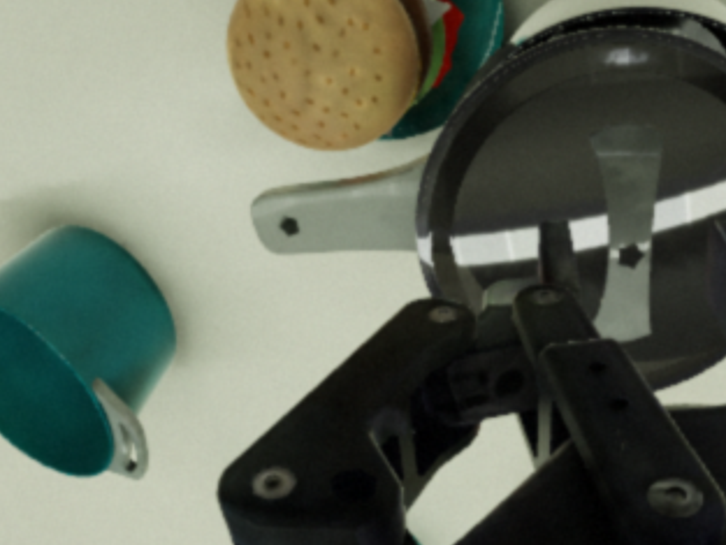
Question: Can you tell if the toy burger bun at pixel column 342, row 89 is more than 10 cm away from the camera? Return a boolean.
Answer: true

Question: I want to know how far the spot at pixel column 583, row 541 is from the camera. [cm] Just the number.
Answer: 7.4

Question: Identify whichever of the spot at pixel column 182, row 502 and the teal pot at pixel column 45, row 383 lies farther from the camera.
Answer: spot at pixel column 182, row 502

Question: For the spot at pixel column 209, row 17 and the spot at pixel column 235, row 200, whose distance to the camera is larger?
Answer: spot at pixel column 235, row 200

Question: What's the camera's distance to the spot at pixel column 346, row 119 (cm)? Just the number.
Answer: 21.0

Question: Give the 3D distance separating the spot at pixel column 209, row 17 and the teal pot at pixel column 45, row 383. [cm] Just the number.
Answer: 24.8

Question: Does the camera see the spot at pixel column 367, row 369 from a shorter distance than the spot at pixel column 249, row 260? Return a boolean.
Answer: true

